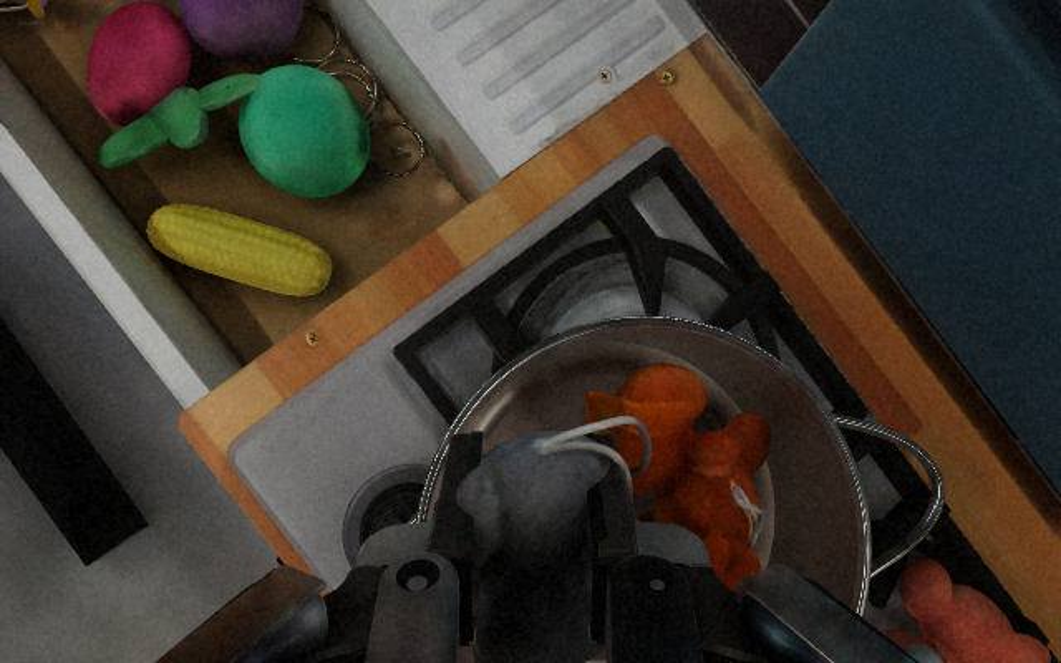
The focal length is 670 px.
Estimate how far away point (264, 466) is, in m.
0.253
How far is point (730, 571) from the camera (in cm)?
19.2
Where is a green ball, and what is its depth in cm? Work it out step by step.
Position in the image: (277, 126)
Edges: (261, 174), (346, 89)
Size in pixels = sqrt((346 - 261)^2 + (174 - 89)^2) = 120 px
Actual size: about 5.9 cm
Depth = focal length * actual size / size in pixels = 670 * 5.9 / 120 = 32.9 cm
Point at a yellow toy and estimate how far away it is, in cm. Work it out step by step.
Position in the image: (194, 227)
Edges: (147, 221), (329, 276)
Size in pixels = sqrt((329 - 147)^2 + (276 - 221)^2) = 190 px
Actual size: about 8.9 cm
Depth = focal length * actual size / size in pixels = 670 * 8.9 / 190 = 31.4 cm
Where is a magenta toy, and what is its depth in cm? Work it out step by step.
Position in the image: (136, 63)
Edges: (101, 163), (189, 43)
Size in pixels = sqrt((189 - 101)^2 + (163 - 43)^2) = 149 px
Actual size: about 7.4 cm
Depth = focal length * actual size / size in pixels = 670 * 7.4 / 149 = 33.3 cm
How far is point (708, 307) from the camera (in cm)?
27.7
